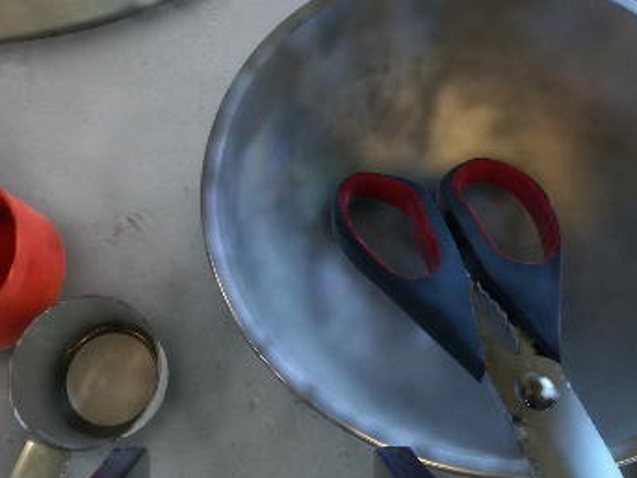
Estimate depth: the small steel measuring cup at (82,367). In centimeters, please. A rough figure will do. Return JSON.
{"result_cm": 23}
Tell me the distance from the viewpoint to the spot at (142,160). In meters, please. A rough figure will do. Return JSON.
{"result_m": 0.27}
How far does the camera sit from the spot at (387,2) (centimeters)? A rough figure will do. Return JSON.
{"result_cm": 23}
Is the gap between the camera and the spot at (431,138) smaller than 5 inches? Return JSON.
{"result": false}
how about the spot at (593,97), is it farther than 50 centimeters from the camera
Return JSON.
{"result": false}
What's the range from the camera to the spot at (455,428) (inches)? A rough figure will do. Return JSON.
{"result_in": 8}
